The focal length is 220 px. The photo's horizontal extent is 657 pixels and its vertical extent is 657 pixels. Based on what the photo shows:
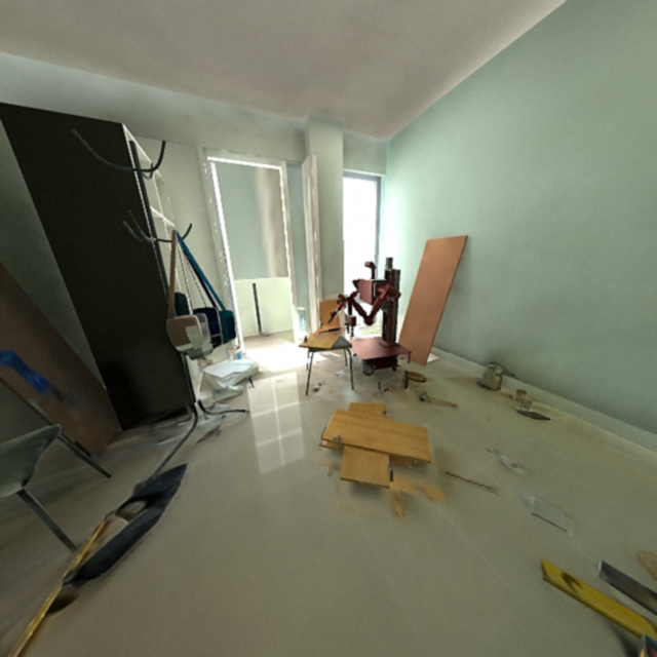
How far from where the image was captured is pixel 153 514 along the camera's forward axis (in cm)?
106.2

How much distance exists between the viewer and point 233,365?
2.38 meters

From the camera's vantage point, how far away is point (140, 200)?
1.36 m

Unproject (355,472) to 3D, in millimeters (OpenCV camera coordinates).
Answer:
(152, 804, 1199)

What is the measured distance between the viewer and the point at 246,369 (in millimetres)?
2304

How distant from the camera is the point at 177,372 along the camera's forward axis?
170.5 cm

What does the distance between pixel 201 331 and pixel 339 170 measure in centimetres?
254.7

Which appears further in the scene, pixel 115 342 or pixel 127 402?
pixel 127 402

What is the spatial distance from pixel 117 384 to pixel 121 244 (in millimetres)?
984

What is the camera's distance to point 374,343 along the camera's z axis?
2502 millimetres

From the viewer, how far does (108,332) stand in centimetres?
146.7

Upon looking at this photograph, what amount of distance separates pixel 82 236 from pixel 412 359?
2981 millimetres

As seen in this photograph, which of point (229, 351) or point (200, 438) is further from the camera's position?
point (229, 351)

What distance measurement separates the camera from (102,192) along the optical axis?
128.8 centimetres

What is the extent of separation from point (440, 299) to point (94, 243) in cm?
286.3

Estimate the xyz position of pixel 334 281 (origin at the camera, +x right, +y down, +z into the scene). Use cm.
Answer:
(7.9, -65.1, 299.7)

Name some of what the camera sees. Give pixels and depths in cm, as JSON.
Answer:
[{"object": "coat stand", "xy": [201, 330], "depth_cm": 125.5}, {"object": "seat", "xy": [50, 436], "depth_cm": 104.5}, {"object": "light-brown wooden boards", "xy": [374, 463], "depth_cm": 124.9}, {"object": "tall brown panel", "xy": [435, 258], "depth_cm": 241.9}]

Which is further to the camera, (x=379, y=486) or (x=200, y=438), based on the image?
(x=200, y=438)
